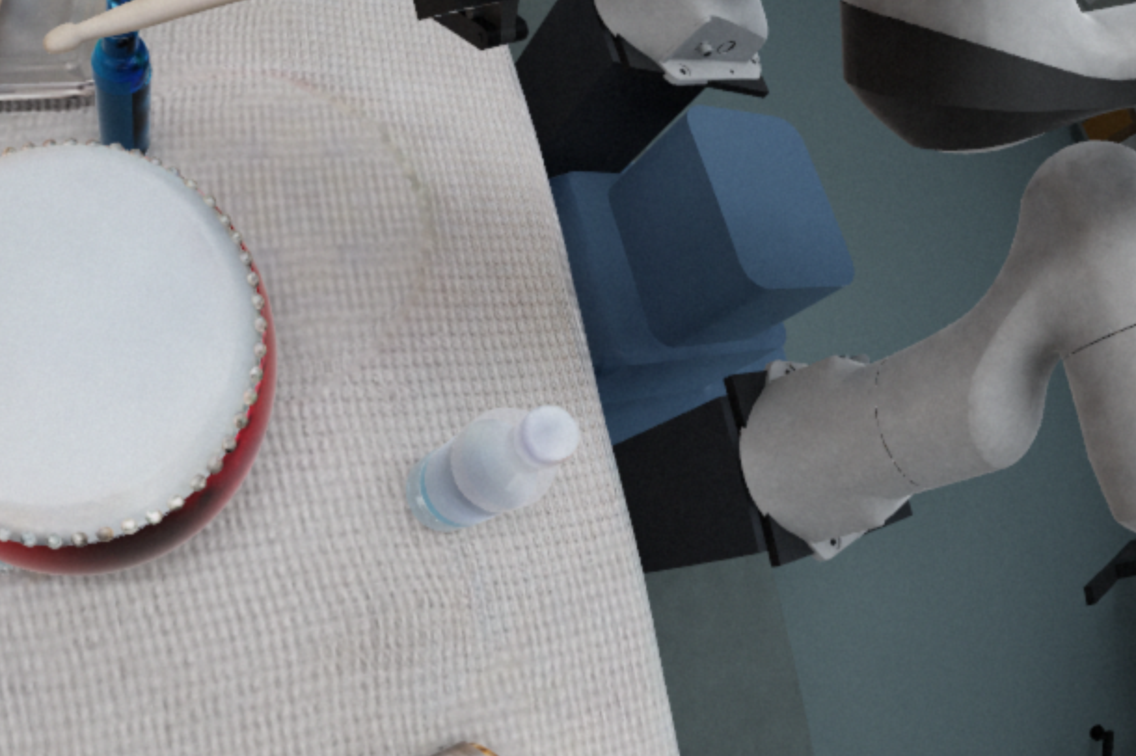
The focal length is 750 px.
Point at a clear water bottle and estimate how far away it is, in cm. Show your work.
Position in the image: (486, 485)
Opposite edges: (455, 435), (498, 514)
Span in the image = √((498 - 455)² + (514 - 435)²) = 90 px
Actual span ≈ 5.0 cm
Depth = focal length × actual span / span in the image = 750 × 5.0 / 90 = 41.7 cm
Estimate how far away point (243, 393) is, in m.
0.356
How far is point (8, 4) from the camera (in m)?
0.476
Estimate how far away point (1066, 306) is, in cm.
36.5
